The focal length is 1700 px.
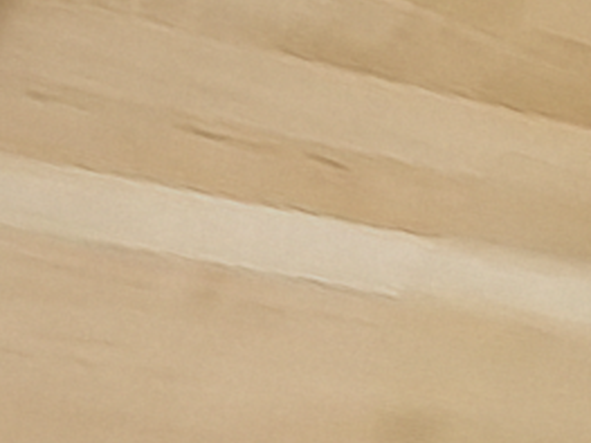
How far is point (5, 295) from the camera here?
1.501 feet

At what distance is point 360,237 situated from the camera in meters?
0.455

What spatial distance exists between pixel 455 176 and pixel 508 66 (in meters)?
0.042

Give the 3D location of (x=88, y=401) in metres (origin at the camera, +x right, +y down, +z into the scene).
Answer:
(-0.061, 0.053, 0.504)

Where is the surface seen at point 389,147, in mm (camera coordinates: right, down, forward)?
(24, -19, 427)

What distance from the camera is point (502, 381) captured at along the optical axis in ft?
1.713

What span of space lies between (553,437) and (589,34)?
192mm

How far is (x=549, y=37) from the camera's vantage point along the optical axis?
401 millimetres

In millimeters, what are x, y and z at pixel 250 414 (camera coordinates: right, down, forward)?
(-14, 59, 520)

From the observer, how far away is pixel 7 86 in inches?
15.52

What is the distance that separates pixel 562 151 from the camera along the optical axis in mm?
436

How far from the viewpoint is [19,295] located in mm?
458

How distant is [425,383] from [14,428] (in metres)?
0.125

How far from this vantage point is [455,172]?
43.7cm

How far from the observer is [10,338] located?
0.473 meters
